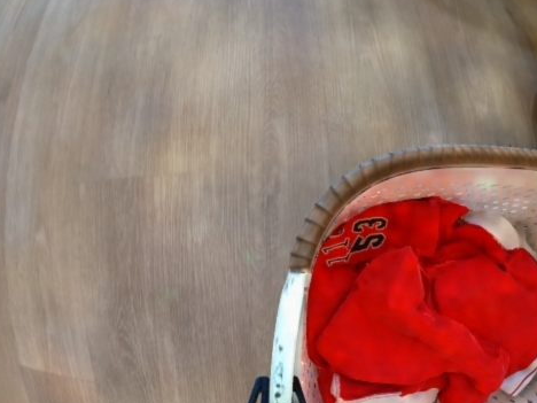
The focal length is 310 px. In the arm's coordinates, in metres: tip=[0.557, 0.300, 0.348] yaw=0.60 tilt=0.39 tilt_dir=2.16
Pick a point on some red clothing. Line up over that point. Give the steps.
Red clothing: at (459, 327)
Going straight down, the gripper lands at: (280, 288)
Error right in the image: about 0.131 m
Error up in the image: about -0.002 m
Image right, in the arm's axes = (cos(yaw), sin(yaw)) = (cos(0.60), sin(0.60)) = (0.825, 0.565)
Image up, in the arm's axes = (-sin(yaw), cos(yaw)) = (-0.565, 0.825)
Move = error right * image right + error up * image up = 0.131 * (0.825, 0.565) + (-0.002) * (-0.565, 0.825) = (0.109, 0.072) m
New position = tip + move = (0.557, 0.300) + (0.109, 0.072) = (0.666, 0.372) m
Length of the move = sqrt(0.109^2 + 0.072^2) = 0.131 m
Lined up before the move (within 0.02 m)? 0.131 >= 0.02, so no
